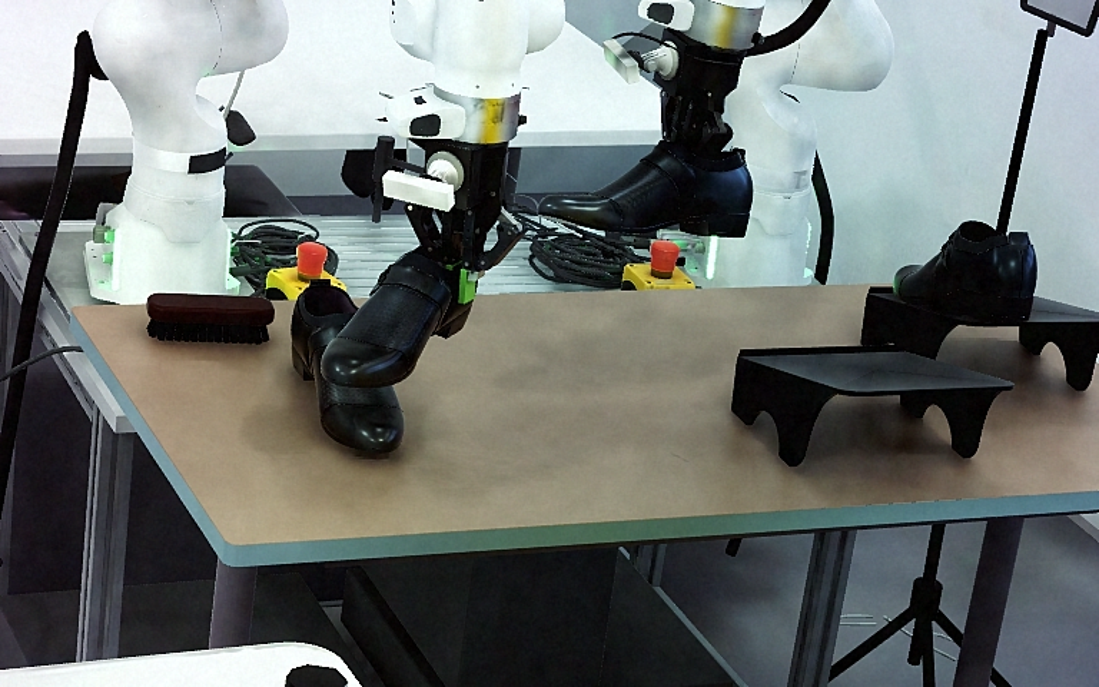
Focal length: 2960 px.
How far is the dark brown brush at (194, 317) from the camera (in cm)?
324.6
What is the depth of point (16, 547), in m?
4.27
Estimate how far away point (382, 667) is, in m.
4.12
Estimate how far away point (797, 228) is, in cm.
391.6
